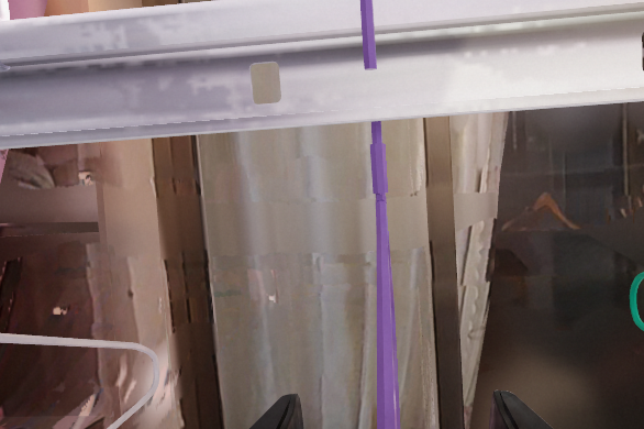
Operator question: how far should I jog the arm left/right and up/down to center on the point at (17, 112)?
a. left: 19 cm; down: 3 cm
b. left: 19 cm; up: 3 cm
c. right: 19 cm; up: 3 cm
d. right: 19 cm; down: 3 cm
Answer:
b. left: 19 cm; up: 3 cm
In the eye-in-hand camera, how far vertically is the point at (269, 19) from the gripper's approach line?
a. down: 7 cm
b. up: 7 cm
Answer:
b. up: 7 cm
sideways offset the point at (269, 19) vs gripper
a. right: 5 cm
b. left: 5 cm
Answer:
b. left: 5 cm
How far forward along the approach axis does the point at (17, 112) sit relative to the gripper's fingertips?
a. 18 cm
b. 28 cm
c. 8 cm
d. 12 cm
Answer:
a. 18 cm
